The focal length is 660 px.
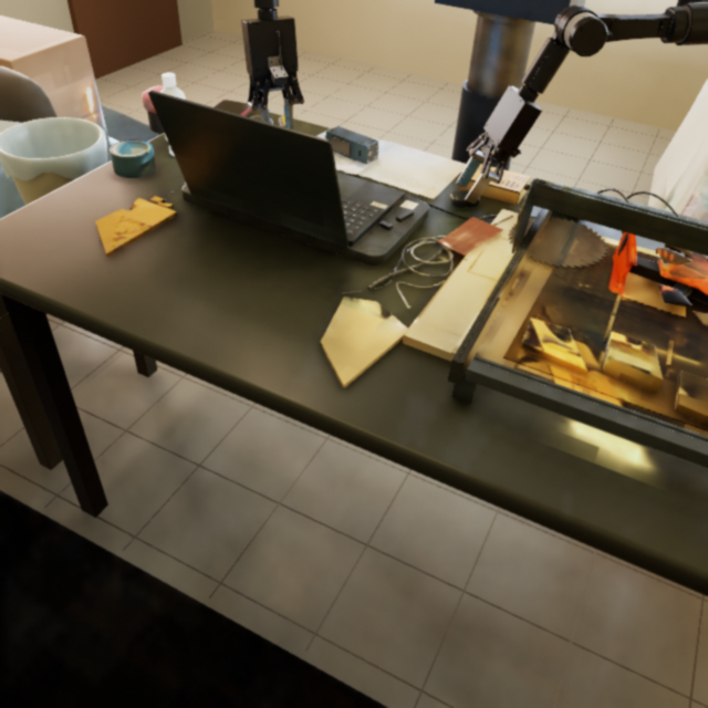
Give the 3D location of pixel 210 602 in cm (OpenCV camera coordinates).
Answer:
(-32.5, 56.3, 150.7)

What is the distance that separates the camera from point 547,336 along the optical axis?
3.348 feet

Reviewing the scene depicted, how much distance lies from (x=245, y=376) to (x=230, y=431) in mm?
962

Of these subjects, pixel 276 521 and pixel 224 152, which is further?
pixel 276 521

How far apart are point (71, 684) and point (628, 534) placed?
1.165 meters

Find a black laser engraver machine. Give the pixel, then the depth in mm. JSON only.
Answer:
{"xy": [646, 216], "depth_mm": 1046}

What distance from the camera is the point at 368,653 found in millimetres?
1437

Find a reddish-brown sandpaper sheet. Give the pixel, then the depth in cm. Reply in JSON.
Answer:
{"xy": [457, 240], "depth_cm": 124.8}

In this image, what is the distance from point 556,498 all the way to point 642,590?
3.101 feet

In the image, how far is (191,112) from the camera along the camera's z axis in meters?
1.096

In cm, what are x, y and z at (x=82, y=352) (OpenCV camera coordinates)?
(-86.4, -0.5, 211.5)

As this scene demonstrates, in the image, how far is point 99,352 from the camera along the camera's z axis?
211.9 centimetres

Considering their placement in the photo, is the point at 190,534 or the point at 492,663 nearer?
the point at 492,663

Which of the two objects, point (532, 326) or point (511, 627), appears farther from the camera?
point (511, 627)

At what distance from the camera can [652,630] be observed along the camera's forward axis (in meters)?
1.507

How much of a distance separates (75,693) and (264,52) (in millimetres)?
1321

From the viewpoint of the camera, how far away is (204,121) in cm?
109.8

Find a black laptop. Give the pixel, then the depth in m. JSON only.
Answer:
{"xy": [303, 165], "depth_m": 1.063}

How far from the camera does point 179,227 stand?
1.269m

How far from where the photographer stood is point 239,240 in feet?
4.082
